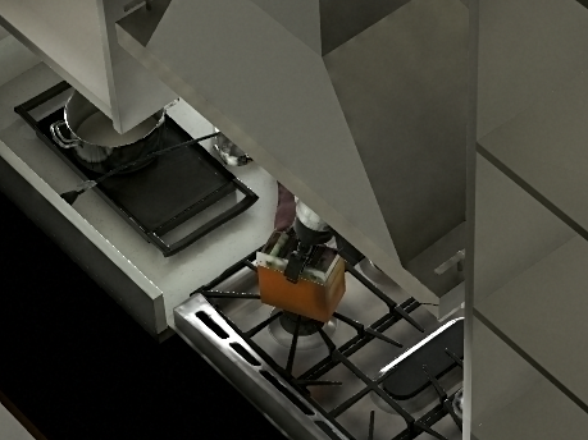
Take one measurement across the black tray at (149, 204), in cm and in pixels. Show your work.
True span ≈ 22.7 cm
Edge pixels: (128, 223), (223, 165)
Span in pixels = √((223 − 128)² + (223 − 165)²) = 111 px
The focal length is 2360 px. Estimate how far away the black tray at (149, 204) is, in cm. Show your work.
Distance = focal length × true span / span in pixels = 2360 × 22.7 / 111 = 482.6 cm
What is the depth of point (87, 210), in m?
4.592
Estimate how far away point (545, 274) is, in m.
3.335
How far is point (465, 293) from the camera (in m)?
3.302
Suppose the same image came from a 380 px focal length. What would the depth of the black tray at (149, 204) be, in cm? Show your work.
Distance = focal length × true span / span in pixels = 380 × 22.7 / 111 = 77.7 cm
